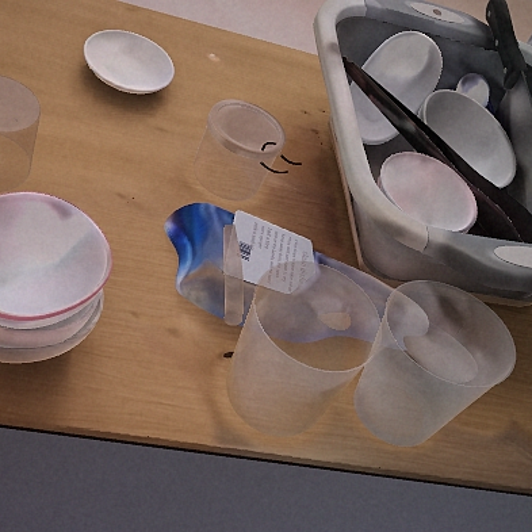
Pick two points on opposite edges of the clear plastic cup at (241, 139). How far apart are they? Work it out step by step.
True span ≈ 8.9 cm
Opposite edges: (214, 194), (258, 105)
Apparent span = √((258 − 214)² + (194 − 105)²) = 99 px
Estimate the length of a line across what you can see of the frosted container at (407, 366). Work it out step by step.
True span ≈ 12.9 cm
Opposite edges: (354, 408), (486, 306)
Apparent span = √((486 − 354)² + (408 − 306)²) = 167 px
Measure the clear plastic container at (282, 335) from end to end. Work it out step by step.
True span ≈ 13.1 cm
Opposite edges: (277, 437), (333, 268)
Apparent span = √((333 − 277)² + (437 − 268)²) = 178 px
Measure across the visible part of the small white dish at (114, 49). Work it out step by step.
True span ≈ 8.7 cm
Opposite edges: (86, 40), (169, 82)
Apparent span = √((169 − 86)² + (82 − 40)²) = 93 px
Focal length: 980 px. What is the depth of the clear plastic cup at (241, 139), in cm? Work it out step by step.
Depth = focal length × true span ÷ apparent span = 980 × 8.9 ÷ 99 = 88.1 cm
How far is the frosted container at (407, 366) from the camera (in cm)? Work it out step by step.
Depth = focal length × true span ÷ apparent span = 980 × 12.9 ÷ 167 = 75.7 cm
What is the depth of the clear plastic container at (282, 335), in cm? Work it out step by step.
Depth = focal length × true span ÷ apparent span = 980 × 13.1 ÷ 178 = 72.1 cm
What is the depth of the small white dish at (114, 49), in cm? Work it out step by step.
Depth = focal length × true span ÷ apparent span = 980 × 8.7 ÷ 93 = 91.7 cm
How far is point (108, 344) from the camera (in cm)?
72.7
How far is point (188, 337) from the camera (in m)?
0.759
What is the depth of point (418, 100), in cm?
95.3
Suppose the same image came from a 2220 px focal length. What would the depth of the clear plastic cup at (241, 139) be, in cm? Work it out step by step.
Depth = focal length × true span ÷ apparent span = 2220 × 8.9 ÷ 99 = 199.6 cm
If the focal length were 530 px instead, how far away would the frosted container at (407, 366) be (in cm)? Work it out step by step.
Depth = focal length × true span ÷ apparent span = 530 × 12.9 ÷ 167 = 40.9 cm
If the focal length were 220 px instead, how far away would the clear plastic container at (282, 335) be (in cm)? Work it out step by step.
Depth = focal length × true span ÷ apparent span = 220 × 13.1 ÷ 178 = 16.2 cm
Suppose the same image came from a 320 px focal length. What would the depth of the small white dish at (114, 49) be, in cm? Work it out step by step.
Depth = focal length × true span ÷ apparent span = 320 × 8.7 ÷ 93 = 29.9 cm
